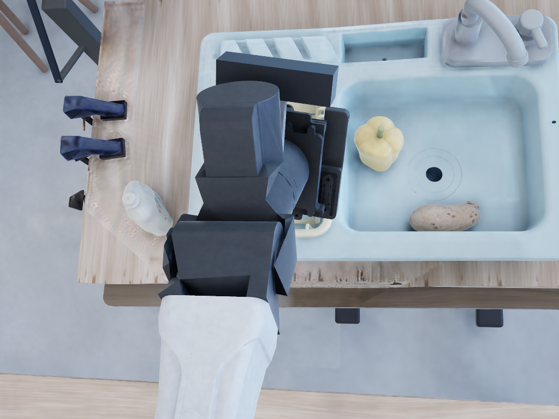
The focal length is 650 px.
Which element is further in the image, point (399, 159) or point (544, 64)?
point (399, 159)

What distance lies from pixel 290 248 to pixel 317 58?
1.156 ft

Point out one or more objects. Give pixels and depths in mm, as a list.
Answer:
- blue clamp (115, 113): 819 mm
- yellow bell pepper (376, 136): 688 mm
- white bottle (154, 216): 738 mm

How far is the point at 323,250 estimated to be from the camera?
0.672m

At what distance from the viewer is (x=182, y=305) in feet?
1.242

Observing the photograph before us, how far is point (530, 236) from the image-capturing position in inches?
25.29

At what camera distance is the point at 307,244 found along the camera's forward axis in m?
0.677

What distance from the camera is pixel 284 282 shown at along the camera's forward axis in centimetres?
40.9

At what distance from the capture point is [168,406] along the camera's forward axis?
34.9cm

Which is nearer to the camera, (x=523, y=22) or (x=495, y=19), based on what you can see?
(x=495, y=19)

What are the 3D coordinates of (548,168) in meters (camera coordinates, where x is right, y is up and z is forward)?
(0.272, 0.042, 0.654)

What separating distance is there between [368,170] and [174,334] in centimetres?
42.1

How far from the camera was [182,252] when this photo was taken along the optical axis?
40.0 centimetres

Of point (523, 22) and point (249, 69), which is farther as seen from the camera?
point (523, 22)

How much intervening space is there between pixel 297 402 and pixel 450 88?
1.294ft

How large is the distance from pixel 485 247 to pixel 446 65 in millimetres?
201

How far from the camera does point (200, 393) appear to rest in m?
0.348

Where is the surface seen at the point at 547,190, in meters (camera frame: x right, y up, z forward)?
(0.270, 0.020, 0.651)
